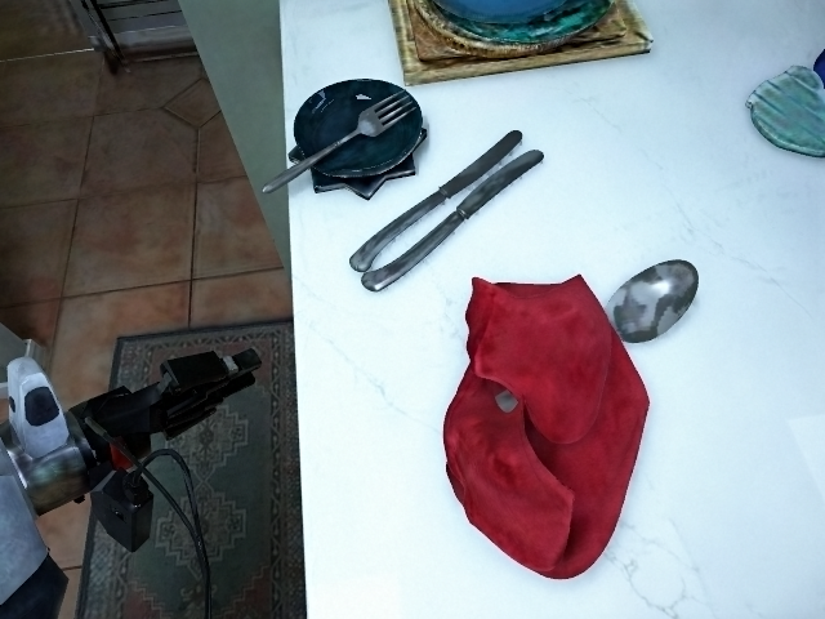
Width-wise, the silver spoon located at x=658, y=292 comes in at 5.2 cm.
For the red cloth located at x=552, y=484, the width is 14.1 cm.
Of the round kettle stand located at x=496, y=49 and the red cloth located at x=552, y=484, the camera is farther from the round kettle stand.
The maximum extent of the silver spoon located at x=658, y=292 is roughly 8.0 cm.
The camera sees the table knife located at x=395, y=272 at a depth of 56.5 cm.
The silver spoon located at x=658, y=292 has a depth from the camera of 53.7 cm.
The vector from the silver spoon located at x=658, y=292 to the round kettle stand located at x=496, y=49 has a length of 31.6 cm.
